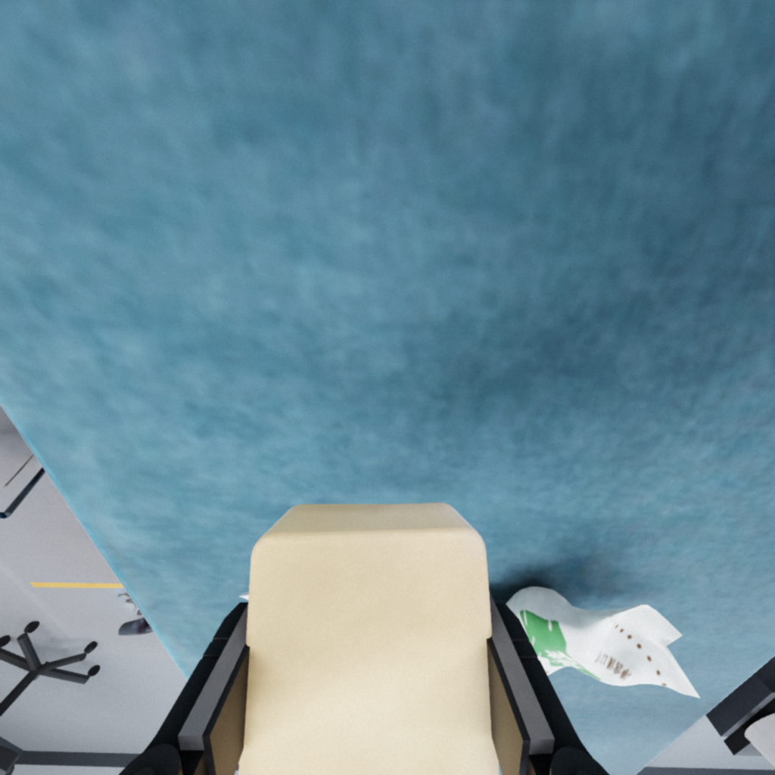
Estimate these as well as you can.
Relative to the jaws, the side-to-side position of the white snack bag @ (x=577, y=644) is 13.5 centimetres right.
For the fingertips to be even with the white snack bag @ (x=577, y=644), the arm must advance 6.7 centimetres.
